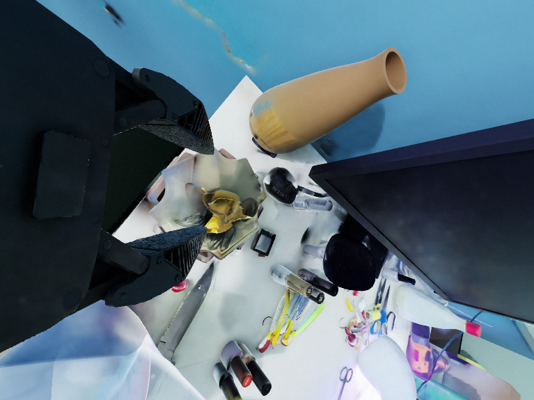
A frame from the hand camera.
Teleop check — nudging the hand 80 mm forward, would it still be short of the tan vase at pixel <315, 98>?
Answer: no
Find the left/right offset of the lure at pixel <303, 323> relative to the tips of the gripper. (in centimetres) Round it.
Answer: right by 8 cm
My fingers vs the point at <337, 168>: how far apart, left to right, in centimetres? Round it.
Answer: right by 13 cm
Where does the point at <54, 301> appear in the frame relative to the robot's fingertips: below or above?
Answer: below
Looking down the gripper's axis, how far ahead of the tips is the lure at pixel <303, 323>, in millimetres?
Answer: approximately 259 mm
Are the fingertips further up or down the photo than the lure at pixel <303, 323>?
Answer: up
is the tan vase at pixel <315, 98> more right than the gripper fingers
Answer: yes
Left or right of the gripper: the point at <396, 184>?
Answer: right
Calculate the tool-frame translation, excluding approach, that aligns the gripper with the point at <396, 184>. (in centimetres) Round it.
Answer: right by 20 cm; up by 1 cm
